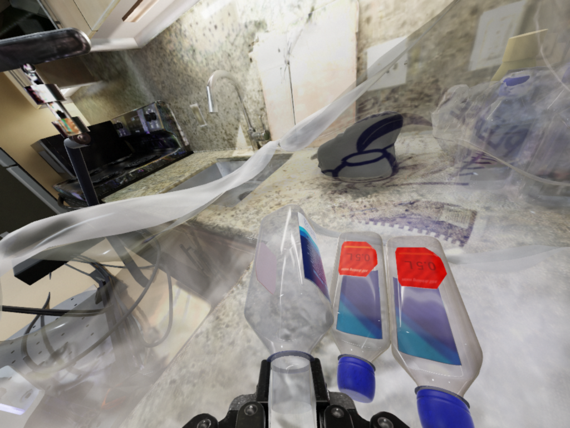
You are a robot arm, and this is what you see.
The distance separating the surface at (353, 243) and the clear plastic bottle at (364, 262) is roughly 1.4 inches.
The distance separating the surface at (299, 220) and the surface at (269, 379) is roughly 5.3 inches.
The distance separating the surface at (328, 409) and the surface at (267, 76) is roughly 37.4 inches.
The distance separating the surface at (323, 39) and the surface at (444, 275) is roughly 29.6 inches.
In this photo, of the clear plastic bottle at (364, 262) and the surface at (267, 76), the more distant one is the surface at (267, 76).
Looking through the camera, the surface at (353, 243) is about 10.2 inches away.
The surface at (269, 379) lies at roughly 4.2 inches from the camera.
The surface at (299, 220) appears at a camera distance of 8.2 inches.
